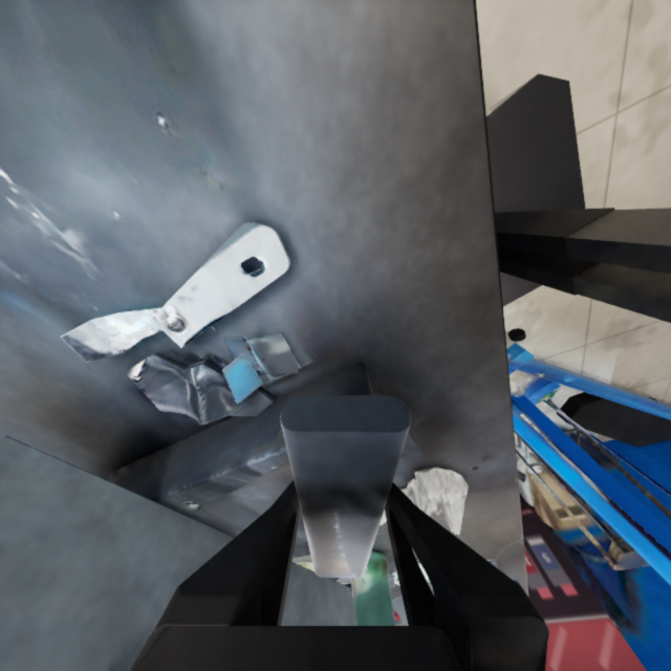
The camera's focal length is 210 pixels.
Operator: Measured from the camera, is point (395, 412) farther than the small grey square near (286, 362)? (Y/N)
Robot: N
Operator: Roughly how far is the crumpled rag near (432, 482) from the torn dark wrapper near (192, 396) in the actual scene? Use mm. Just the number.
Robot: 260
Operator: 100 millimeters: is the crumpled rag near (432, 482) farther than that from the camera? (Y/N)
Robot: Y
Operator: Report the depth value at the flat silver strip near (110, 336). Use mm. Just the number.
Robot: 140
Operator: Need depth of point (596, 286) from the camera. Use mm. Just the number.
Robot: 399
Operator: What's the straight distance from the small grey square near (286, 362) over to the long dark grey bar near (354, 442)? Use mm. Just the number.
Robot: 100
